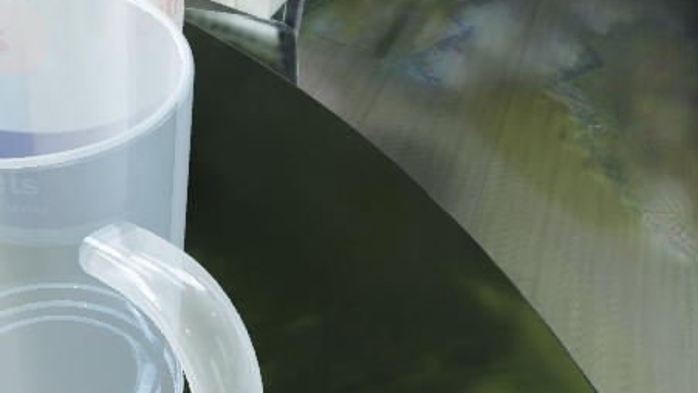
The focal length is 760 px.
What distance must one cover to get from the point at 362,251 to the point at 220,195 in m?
0.074

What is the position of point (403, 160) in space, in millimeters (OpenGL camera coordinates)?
(119, 80, -1672)

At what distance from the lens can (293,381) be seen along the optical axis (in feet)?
0.990

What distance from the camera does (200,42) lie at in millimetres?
469

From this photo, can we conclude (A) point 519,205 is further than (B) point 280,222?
Yes

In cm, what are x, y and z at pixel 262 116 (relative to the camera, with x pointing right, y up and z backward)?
(-4.8, 4.4, -42.6)

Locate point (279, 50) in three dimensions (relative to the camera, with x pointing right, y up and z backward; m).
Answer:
(-0.094, 0.197, -1.031)

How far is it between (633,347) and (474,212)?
40.6 cm

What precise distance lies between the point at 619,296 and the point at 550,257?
0.151 meters

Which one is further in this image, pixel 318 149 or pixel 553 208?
pixel 553 208

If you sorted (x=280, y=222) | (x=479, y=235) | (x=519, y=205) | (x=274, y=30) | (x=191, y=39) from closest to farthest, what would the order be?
(x=280, y=222) → (x=191, y=39) → (x=274, y=30) → (x=479, y=235) → (x=519, y=205)

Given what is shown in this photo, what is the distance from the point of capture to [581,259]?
154.4 cm

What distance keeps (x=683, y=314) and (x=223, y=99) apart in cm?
130.6

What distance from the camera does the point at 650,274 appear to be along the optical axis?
5.086 feet

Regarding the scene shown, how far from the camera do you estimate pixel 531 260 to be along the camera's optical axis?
1511 millimetres

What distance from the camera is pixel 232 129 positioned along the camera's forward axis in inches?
16.23

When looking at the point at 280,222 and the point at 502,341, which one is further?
the point at 280,222

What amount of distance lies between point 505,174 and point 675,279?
416mm

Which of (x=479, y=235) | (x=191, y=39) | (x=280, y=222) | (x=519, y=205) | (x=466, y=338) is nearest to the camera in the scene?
(x=466, y=338)

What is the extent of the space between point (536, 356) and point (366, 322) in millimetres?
77

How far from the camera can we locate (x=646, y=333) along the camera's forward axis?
1424 mm

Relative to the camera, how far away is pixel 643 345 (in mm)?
1399

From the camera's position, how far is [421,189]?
406mm
